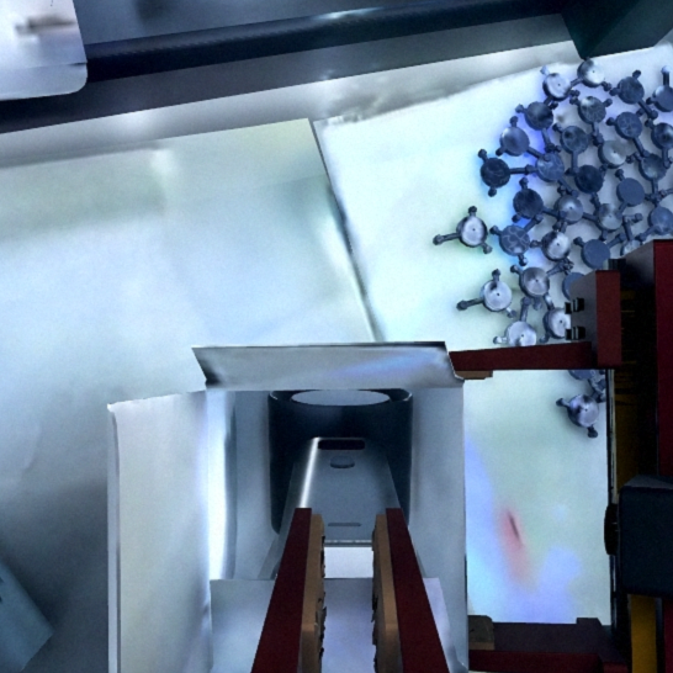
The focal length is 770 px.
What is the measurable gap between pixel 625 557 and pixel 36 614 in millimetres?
254

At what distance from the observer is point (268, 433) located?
30.8 centimetres

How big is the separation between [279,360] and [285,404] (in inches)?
5.54

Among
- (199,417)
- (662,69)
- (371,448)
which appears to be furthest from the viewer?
(662,69)

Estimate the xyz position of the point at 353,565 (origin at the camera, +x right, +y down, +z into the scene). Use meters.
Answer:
(0.004, 0.053, 0.178)

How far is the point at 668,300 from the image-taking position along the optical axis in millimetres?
193

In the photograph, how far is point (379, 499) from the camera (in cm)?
21.2

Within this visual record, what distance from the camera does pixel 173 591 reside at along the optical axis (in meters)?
0.15

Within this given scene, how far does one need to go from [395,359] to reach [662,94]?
43.6 cm

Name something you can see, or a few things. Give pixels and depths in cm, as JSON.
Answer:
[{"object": "dark rail", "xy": [195, 52], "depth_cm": 41.5}]

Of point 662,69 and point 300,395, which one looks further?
point 662,69

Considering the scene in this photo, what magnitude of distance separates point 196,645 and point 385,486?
0.08 meters

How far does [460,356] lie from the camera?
0.21 m

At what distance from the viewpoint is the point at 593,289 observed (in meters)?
0.20

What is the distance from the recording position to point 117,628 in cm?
10.2

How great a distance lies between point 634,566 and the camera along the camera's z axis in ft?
0.55

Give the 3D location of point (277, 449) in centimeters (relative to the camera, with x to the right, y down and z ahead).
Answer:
(-2.3, 4.4, 30.1)

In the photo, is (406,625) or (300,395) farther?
(300,395)
